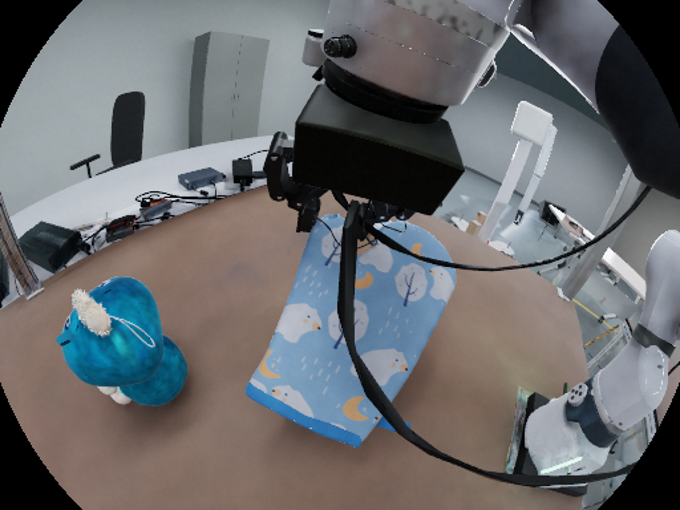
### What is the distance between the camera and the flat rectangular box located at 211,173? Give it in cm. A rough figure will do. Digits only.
82

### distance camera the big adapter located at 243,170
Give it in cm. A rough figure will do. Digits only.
84

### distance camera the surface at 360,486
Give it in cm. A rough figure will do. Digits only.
21

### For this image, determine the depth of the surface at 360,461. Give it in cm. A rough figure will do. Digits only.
24

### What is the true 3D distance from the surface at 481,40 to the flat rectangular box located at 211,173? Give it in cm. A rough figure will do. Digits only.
96

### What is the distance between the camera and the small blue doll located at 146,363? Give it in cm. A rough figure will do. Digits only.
17

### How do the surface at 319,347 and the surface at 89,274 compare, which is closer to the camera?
surface at 319,347

